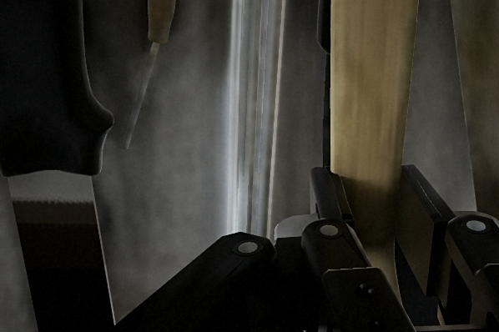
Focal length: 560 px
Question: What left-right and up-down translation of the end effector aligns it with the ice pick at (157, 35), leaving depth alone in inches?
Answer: 2.5 inches to the left, then 1.7 inches up

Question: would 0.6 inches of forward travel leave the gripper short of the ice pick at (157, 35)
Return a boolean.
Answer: true

